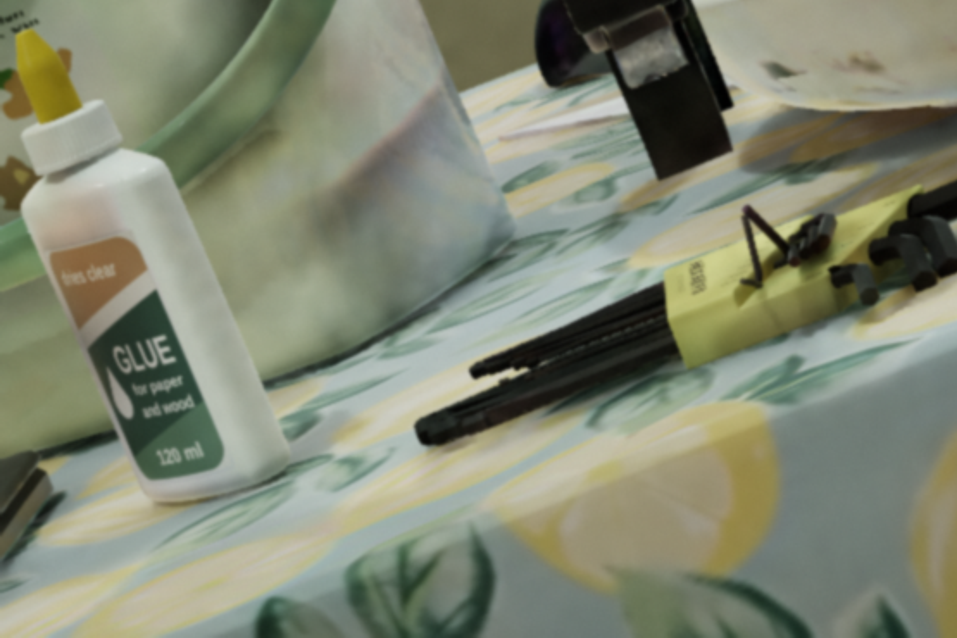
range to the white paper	6.0 ft
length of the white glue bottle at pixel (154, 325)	0.3 ft
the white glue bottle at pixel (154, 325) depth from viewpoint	4.4 ft
